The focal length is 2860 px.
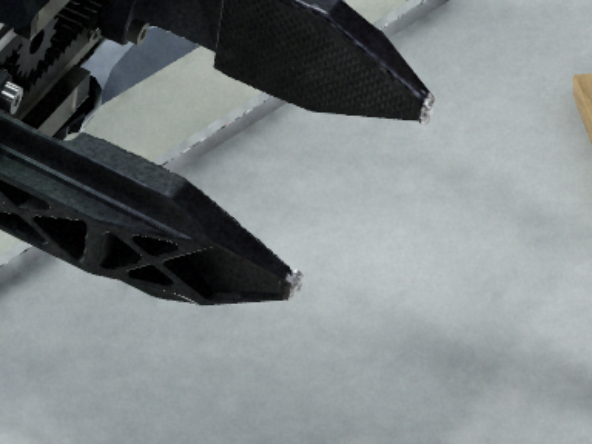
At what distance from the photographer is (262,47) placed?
633 millimetres

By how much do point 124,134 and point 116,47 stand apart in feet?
0.543

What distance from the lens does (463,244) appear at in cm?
75.2

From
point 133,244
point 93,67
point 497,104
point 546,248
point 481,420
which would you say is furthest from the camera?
point 93,67

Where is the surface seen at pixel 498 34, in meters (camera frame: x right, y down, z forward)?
(0.059, -0.054, 0.828)

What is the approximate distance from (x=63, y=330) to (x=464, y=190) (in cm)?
11.7

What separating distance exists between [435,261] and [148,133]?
4.13 inches

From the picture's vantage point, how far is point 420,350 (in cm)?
72.0

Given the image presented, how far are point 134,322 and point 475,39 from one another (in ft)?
0.501

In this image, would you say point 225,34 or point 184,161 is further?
point 184,161

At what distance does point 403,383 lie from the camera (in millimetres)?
710

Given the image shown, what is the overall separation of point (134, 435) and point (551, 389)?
103 millimetres

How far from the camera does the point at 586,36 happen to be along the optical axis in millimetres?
825

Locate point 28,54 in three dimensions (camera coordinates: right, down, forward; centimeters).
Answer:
(-5.8, -3.6, 61.7)

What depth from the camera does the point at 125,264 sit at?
1.914 feet

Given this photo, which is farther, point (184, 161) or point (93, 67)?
point (93, 67)

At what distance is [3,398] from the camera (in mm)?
715

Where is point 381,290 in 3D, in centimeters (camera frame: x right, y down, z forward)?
(2.2, 1.8, 73.9)

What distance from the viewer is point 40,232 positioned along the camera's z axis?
0.587 m

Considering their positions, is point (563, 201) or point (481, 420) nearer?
point (481, 420)

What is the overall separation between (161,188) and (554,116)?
0.242m

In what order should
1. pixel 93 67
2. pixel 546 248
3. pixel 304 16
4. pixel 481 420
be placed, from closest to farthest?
pixel 304 16 < pixel 481 420 < pixel 546 248 < pixel 93 67

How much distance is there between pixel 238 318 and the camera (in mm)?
734
